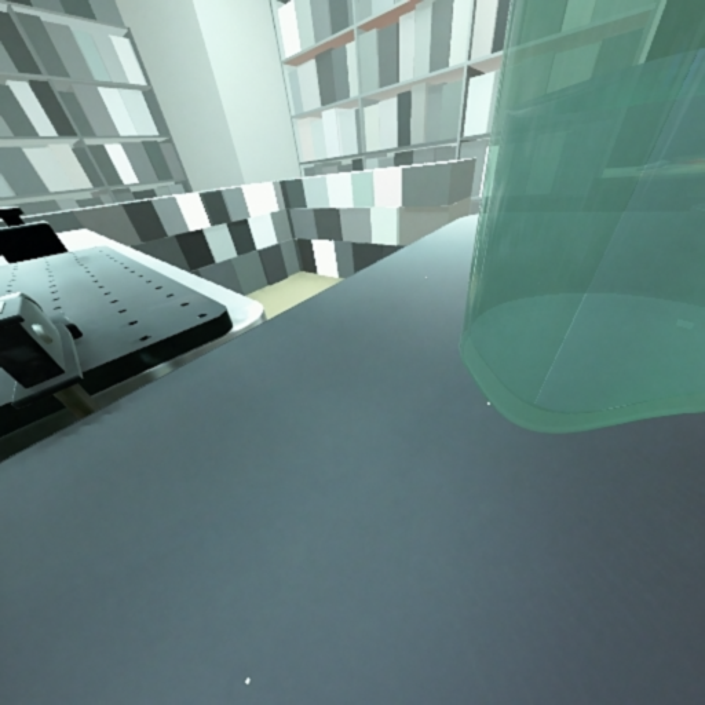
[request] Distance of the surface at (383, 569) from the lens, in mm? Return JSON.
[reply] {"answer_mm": 54}
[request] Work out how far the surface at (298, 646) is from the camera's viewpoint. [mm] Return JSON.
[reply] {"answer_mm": 46}
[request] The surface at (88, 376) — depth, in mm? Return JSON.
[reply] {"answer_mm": 119}
